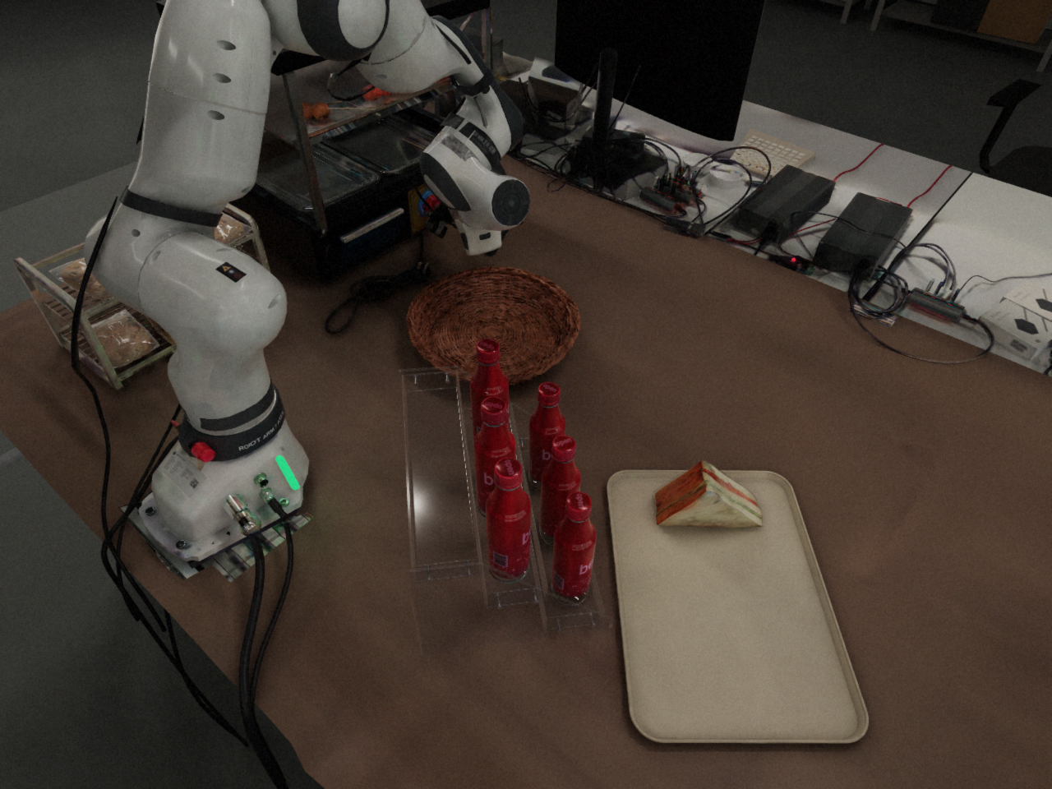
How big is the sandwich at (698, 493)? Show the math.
True span: about 13.8 cm
Edge pixels: (651, 493), (752, 493)
Span in pixels = 752 - 651 = 101 px
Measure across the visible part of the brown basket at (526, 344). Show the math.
True span: about 29.3 cm
Edge pixels: (412, 299), (573, 343)
Span in pixels = sqrt((573 - 412)^2 + (343 - 299)^2) = 167 px
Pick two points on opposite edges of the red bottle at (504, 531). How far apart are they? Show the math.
True span: about 4.8 cm
Edge pixels: (486, 531), (530, 531)
Span in pixels = 530 - 486 = 44 px
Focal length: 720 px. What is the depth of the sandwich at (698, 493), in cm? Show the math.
Distance = focal length * true span / span in pixels = 720 * 13.8 / 101 = 98.4 cm
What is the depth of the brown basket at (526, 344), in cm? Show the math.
Distance = focal length * true span / span in pixels = 720 * 29.3 / 167 = 126.3 cm
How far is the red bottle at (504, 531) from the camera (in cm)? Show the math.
Distance = focal length * true span / span in pixels = 720 * 4.8 / 44 = 78.5 cm
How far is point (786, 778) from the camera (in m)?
0.769
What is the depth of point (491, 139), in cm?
109.0
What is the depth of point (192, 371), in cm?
80.0
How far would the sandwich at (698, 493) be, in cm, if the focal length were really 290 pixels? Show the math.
Distance = focal length * true span / span in pixels = 290 * 13.8 / 101 = 39.6 cm
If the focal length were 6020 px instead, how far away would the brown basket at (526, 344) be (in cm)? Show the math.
Distance = focal length * true span / span in pixels = 6020 * 29.3 / 167 = 1056.2 cm
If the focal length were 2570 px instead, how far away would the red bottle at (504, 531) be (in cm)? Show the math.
Distance = focal length * true span / span in pixels = 2570 * 4.8 / 44 = 280.4 cm
